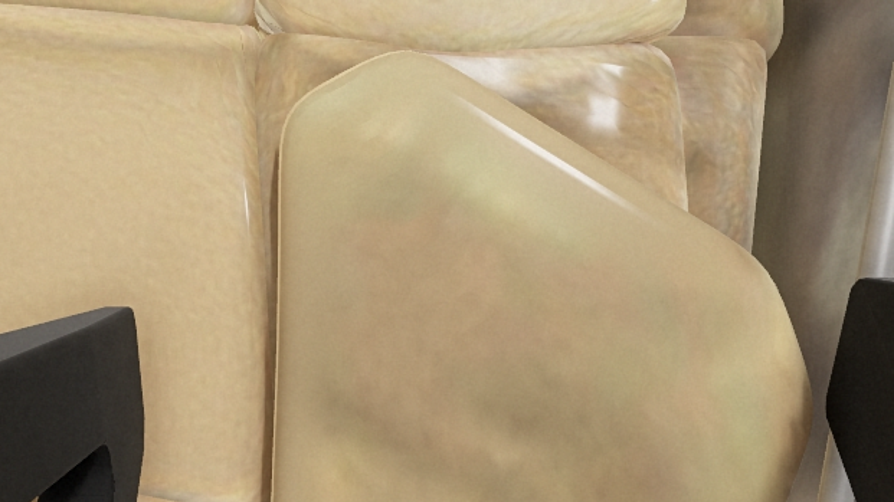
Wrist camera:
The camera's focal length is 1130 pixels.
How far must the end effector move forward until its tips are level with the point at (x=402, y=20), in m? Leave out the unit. 0.025
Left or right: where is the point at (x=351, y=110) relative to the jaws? left
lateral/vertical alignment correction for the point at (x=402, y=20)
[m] left by 0.007 / up by 0.026
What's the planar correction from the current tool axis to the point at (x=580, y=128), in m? right by 0.011 / up by 0.016
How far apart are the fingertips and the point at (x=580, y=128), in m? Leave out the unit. 0.028
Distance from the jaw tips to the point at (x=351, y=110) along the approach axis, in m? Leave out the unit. 0.008
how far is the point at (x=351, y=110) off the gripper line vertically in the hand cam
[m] up by 0.021
